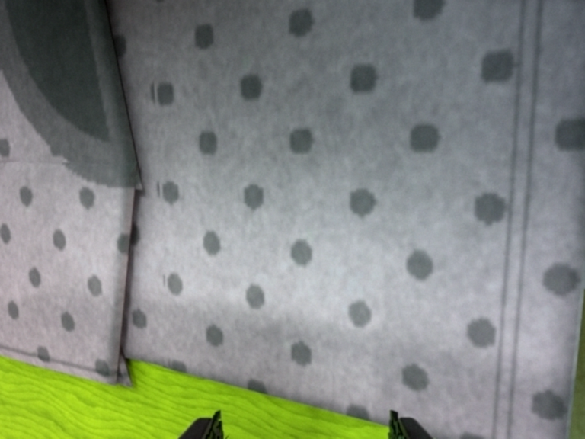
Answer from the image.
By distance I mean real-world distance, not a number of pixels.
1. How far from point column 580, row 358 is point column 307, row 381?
Approx. 12.8cm.
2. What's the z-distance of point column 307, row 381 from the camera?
Approx. 15.3cm.
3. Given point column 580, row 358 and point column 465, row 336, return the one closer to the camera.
Point column 465, row 336.
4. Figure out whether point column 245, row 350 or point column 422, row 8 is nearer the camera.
Point column 422, row 8.
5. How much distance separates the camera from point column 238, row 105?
Approx. 14.8cm.
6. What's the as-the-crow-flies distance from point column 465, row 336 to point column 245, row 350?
Approx. 7.7cm.
